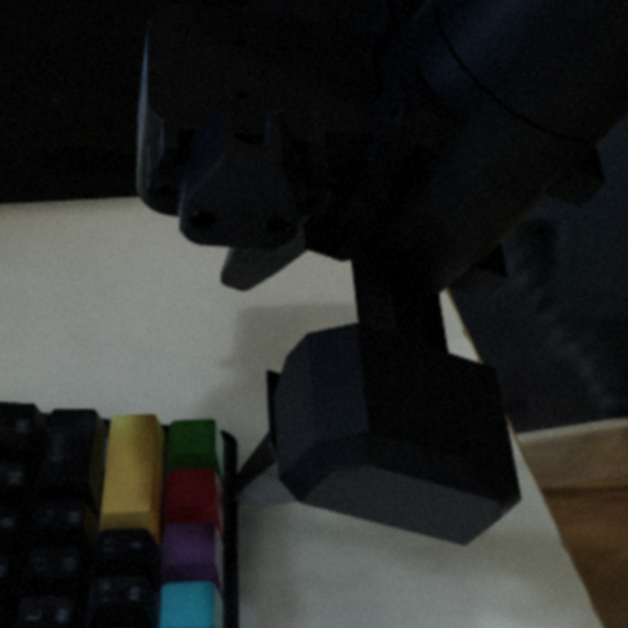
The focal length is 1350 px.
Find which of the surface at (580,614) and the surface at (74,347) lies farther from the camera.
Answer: The surface at (74,347)
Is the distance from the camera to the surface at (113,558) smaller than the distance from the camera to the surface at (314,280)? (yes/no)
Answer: Yes
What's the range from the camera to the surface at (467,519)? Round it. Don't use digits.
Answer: Thirty-four centimetres
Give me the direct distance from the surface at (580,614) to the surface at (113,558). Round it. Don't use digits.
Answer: Fourteen centimetres
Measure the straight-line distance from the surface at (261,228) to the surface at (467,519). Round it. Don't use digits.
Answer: Nine centimetres
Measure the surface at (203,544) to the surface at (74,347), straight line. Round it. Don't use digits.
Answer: Fourteen centimetres
